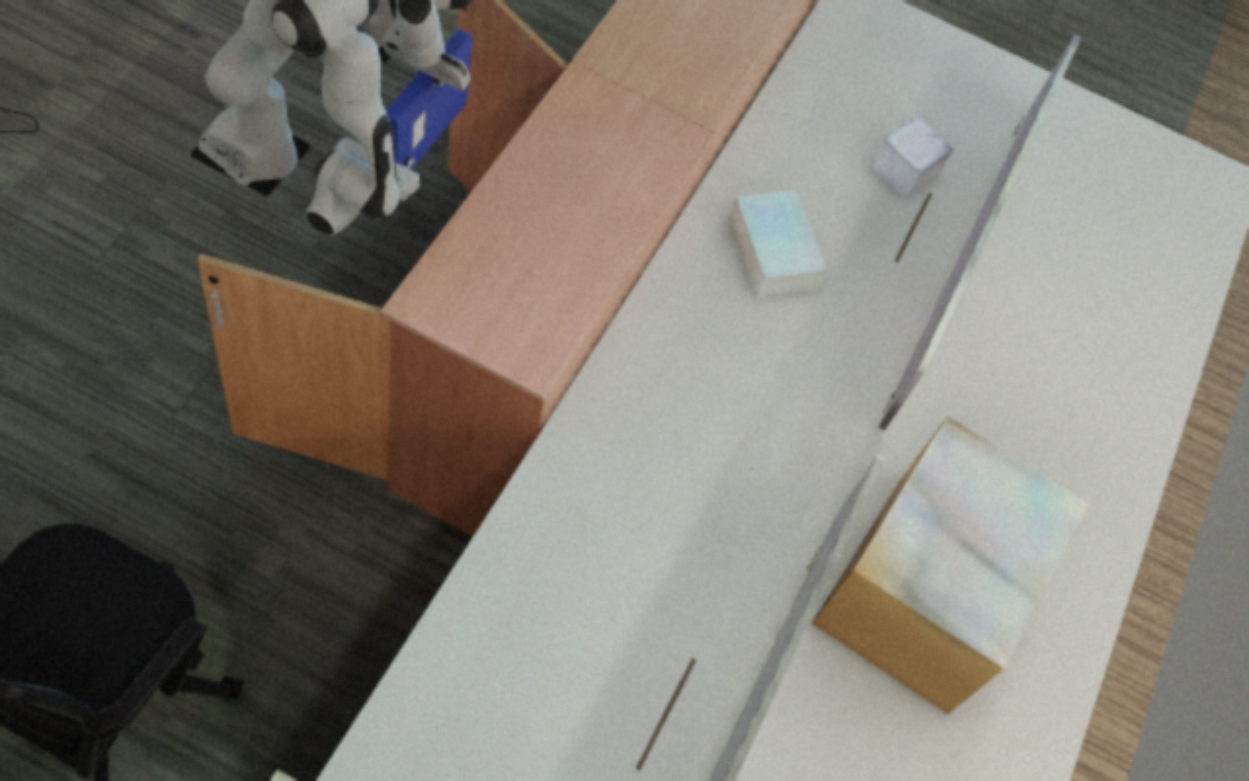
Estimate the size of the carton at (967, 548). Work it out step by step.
Real size ≈ 52.6 cm
Edges: (889, 675), (1021, 463)
Size in pixels = sqrt((1021 - 889)^2 + (675 - 463)^2) = 250 px
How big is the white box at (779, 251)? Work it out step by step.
Real size ≈ 26.7 cm
Edges: (760, 193), (794, 292)
Size in pixels = sqrt((794 - 760)^2 + (292 - 193)^2) = 105 px
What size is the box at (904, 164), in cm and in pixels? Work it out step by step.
Real size ≈ 18.1 cm
Edges: (886, 183), (936, 132)
Size in pixels = sqrt((936 - 886)^2 + (183 - 132)^2) = 71 px
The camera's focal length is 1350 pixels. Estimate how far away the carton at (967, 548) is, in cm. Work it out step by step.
Distance = focal length * real size / size in pixels = 1350 * 52.6 / 250 = 284.0 cm
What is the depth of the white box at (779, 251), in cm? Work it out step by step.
Distance = focal length * real size / size in pixels = 1350 * 26.7 / 105 = 343.3 cm
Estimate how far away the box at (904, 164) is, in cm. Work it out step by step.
Distance = focal length * real size / size in pixels = 1350 * 18.1 / 71 = 344.2 cm
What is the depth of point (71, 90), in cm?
422.9
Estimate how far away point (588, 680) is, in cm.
276.9
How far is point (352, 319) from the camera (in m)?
3.023
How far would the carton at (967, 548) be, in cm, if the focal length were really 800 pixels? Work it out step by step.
Distance = focal length * real size / size in pixels = 800 * 52.6 / 250 = 168.3 cm
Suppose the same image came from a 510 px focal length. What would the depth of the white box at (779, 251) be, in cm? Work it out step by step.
Distance = focal length * real size / size in pixels = 510 * 26.7 / 105 = 129.7 cm
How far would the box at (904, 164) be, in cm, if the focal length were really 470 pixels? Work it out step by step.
Distance = focal length * real size / size in pixels = 470 * 18.1 / 71 = 119.8 cm
